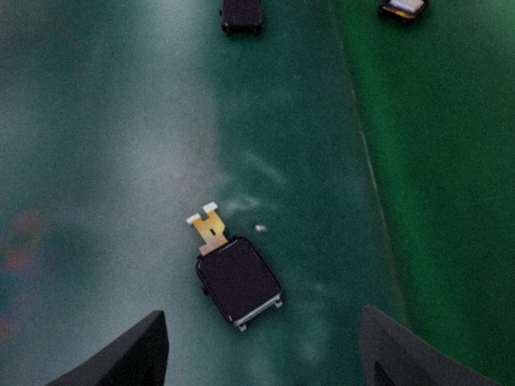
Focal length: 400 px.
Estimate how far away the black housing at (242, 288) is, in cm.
23.9
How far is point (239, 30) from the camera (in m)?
0.359
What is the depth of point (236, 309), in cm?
22.1
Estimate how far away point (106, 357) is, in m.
0.080
